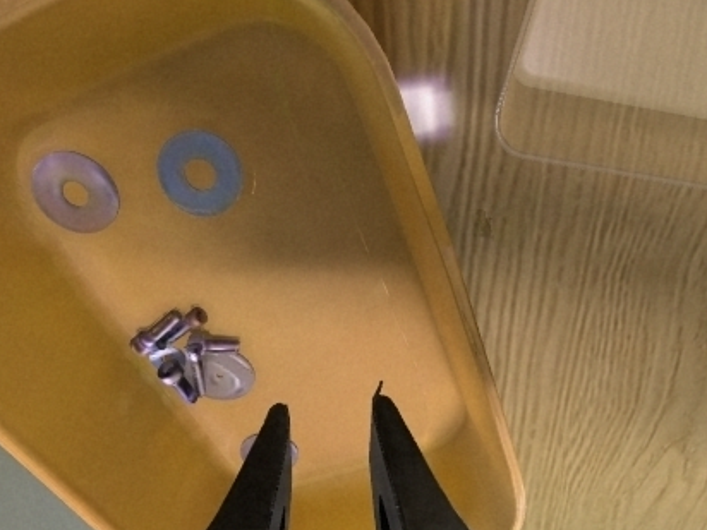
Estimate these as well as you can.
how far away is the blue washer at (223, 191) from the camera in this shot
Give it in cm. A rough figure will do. 16
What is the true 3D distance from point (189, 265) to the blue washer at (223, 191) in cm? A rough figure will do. 4
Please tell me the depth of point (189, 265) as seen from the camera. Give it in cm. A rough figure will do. 18
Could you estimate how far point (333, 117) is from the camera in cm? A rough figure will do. 15
